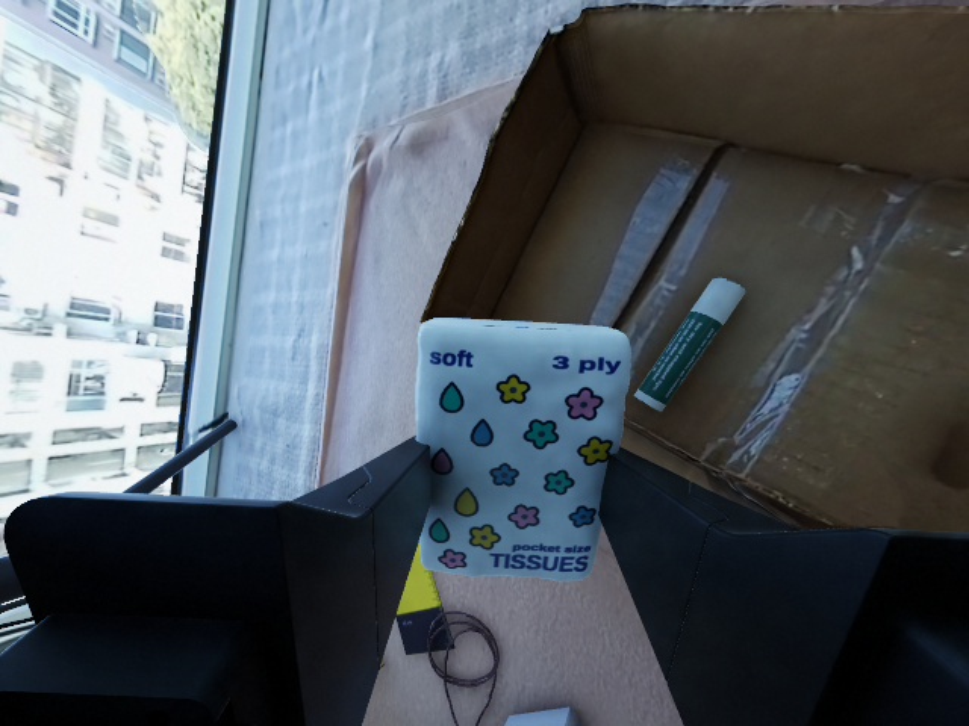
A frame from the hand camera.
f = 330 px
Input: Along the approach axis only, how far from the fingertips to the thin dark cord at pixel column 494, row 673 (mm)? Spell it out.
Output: Sixty-five millimetres
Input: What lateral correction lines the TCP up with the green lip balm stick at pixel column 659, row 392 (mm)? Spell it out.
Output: Eighty-three millimetres to the right
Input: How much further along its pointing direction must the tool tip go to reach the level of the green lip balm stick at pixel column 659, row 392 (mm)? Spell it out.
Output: Sixty-five millimetres
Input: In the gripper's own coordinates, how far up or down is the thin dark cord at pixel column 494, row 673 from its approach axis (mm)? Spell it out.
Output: Two hundred eight millimetres down
